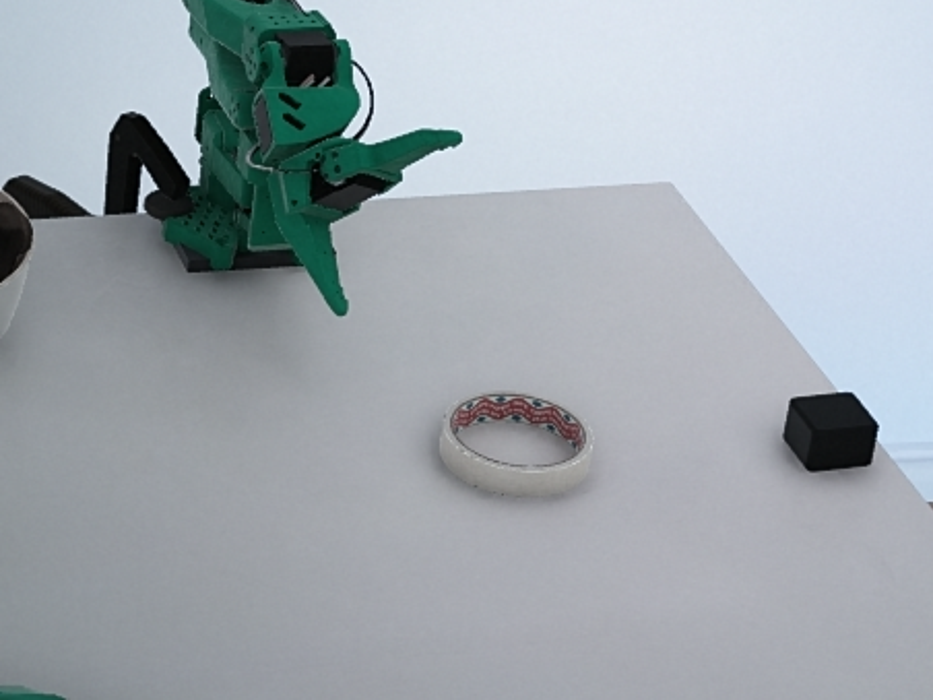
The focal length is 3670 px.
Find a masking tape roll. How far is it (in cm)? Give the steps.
Pixel: (572, 424)
Edge pixels: (441, 433), (590, 454)
Size in pixels = sqrt((590 - 441)^2 + (454 - 433)^2) = 150 px
Physical size ≈ 8.9 cm
Depth = focal length * physical size / size in pixels = 3670 * 8.9 / 150 = 217.8 cm
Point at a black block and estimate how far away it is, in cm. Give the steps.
Pixel: (828, 420)
Edge pixels: (782, 437), (879, 426)
Size in pixels = sqrt((879 - 782)^2 + (437 - 426)^2) = 98 px
Physical size ≈ 6.2 cm
Depth = focal length * physical size / size in pixels = 3670 * 6.2 / 98 = 232.2 cm
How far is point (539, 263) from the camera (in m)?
2.437
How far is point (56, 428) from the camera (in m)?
2.179
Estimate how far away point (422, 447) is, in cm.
221.4
